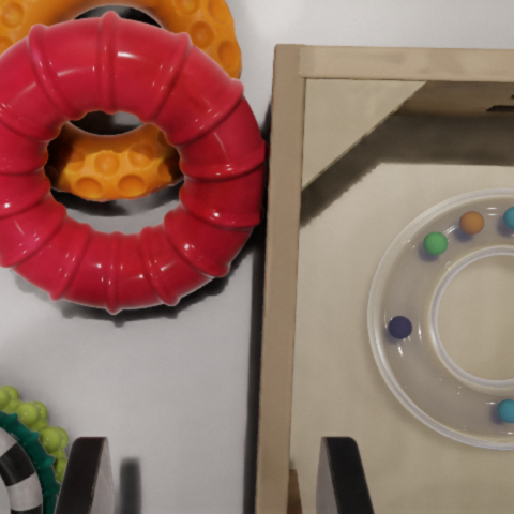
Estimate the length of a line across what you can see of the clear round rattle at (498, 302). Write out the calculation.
True span ~ 8.1 cm
Opposite edges: (498, 187), (498, 449)
Span in pixels = 449 - 187 = 262 px
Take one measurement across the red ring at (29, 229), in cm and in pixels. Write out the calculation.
True span ~ 8.8 cm
Opposite edges: (90, 18), (135, 308)
Span in pixels = sqrt((135 - 90)**2 + (308 - 18)**2) = 293 px
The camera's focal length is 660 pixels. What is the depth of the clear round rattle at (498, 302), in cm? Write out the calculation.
Depth = focal length * true span / span in pixels = 660 * 8.1 / 262 = 20.4 cm
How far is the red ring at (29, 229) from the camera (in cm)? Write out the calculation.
Depth = focal length * true span / span in pixels = 660 * 8.8 / 293 = 19.8 cm
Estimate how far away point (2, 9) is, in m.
0.211
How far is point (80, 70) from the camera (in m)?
0.173
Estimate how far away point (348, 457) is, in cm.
12.6
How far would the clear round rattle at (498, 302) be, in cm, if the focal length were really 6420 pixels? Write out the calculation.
Depth = focal length * true span / span in pixels = 6420 * 8.1 / 262 = 198.5 cm
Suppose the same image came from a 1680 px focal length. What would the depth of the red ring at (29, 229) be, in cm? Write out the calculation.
Depth = focal length * true span / span in pixels = 1680 * 8.8 / 293 = 50.5 cm
